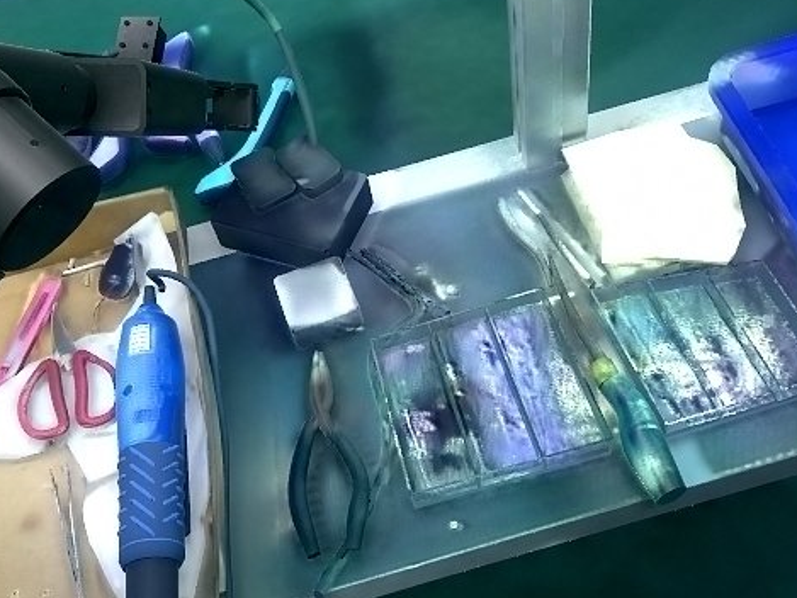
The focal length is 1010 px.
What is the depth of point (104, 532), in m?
0.676
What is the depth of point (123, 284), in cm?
78.8
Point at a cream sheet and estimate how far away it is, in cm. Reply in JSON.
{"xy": [675, 209], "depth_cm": 74.8}
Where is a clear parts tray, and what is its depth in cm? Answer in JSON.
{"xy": [381, 344], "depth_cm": 72.1}
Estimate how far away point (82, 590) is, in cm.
65.0
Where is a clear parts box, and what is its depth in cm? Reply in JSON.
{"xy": [775, 388], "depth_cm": 65.7}
